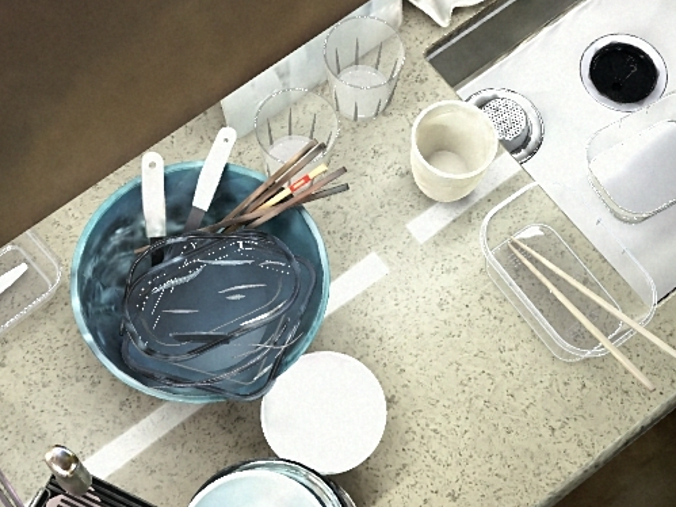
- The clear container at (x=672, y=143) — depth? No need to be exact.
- About 5 feet
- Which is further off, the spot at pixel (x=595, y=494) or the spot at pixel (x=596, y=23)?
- The spot at pixel (x=595, y=494)
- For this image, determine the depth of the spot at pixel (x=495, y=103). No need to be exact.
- About 5 feet
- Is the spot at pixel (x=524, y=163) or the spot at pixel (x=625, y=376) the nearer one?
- The spot at pixel (x=625, y=376)
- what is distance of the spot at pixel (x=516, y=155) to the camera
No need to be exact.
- About 5 feet
